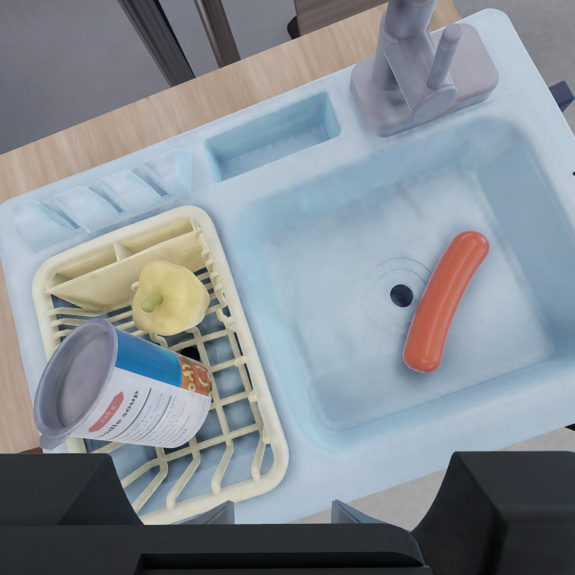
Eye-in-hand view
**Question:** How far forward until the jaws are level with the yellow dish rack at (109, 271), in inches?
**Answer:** 4.6 in along the approach axis.

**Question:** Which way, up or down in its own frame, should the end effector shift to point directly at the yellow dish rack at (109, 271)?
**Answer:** It's up in the gripper's frame.

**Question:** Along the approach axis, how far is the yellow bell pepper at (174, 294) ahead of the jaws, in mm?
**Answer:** 88 mm forward.

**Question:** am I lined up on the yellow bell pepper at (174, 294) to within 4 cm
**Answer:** No.

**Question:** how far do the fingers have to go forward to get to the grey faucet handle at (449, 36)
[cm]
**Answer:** Approx. 6.2 cm.

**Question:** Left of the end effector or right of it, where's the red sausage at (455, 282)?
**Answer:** It's right for the red sausage at (455, 282).

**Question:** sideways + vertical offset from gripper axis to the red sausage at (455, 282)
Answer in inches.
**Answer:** You'd move 4.8 in right and 2.4 in up.

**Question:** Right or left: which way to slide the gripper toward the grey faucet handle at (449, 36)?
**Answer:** Right for the grey faucet handle at (449, 36).

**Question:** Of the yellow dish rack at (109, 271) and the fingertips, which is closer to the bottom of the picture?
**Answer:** The fingertips are nearer the bottom of the picture than the yellow dish rack at (109, 271).

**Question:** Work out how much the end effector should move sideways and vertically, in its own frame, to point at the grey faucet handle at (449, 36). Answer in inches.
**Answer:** Move 2.8 in right and 7.4 in up.

